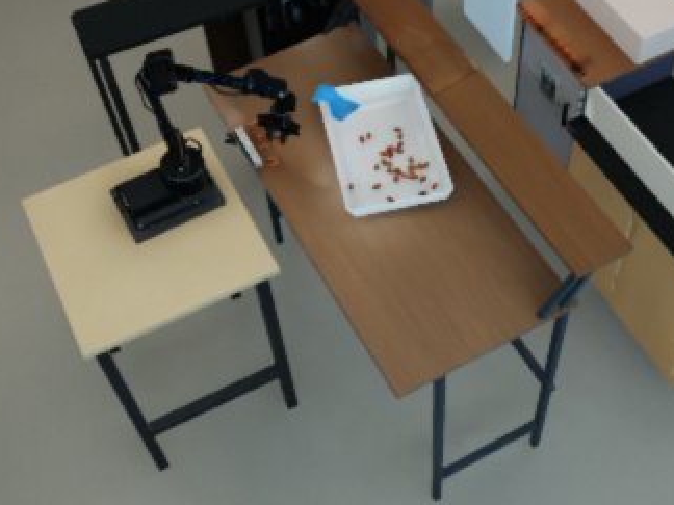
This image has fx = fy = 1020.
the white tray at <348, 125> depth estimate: 2.44 m
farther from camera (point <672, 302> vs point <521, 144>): Point <672, 302>
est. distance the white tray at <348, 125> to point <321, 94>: 0.10 m
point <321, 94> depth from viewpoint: 2.45 m
